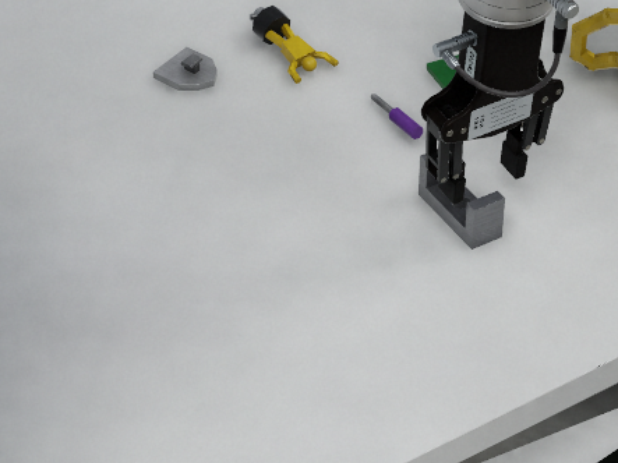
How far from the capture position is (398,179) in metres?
1.384

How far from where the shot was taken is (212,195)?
4.500 feet

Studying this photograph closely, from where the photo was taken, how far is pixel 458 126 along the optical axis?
1.236m

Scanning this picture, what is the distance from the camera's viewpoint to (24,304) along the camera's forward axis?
1.294 meters

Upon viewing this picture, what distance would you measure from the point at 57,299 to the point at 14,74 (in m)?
0.240

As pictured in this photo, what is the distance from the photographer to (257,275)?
4.308 ft

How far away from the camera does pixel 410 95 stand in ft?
4.763

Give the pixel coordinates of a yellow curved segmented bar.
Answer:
[590,62]

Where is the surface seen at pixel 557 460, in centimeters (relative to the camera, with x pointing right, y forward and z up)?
(16.2, 133.7, -14.9)

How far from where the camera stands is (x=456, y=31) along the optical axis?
1.509 meters

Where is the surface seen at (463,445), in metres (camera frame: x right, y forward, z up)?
(0.092, 1.218, -0.127)

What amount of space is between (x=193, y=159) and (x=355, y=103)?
0.417 feet

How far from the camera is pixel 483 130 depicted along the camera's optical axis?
4.108ft
